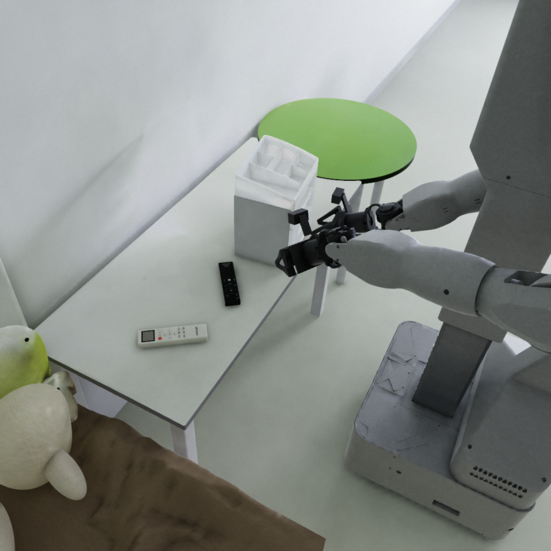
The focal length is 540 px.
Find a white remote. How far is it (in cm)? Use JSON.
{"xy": [165, 336], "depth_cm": 128.6}
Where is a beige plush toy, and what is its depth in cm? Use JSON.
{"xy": [32, 422], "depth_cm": 103.7}
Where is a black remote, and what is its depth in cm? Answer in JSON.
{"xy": [230, 287], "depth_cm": 141.7}
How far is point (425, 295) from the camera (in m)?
0.974
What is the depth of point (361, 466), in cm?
158.4
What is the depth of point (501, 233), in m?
1.092
